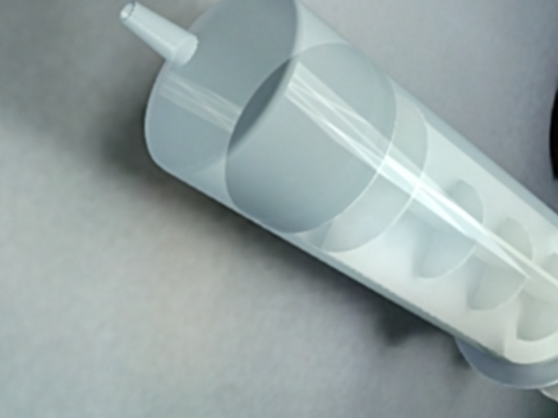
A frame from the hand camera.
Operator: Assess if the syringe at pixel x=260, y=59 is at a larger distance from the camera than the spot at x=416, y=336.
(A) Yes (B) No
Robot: B
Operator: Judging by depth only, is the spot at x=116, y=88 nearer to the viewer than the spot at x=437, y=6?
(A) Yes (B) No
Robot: A
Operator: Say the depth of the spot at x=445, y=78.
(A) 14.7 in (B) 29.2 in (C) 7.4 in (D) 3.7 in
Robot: A
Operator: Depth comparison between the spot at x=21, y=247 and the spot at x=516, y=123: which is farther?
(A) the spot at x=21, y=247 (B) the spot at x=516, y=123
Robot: B
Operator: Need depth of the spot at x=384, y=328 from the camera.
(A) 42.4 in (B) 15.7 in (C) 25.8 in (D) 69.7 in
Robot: B
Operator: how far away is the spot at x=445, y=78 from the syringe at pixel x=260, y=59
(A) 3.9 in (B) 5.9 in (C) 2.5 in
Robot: B
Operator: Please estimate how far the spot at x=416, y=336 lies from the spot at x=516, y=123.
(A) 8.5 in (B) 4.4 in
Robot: B
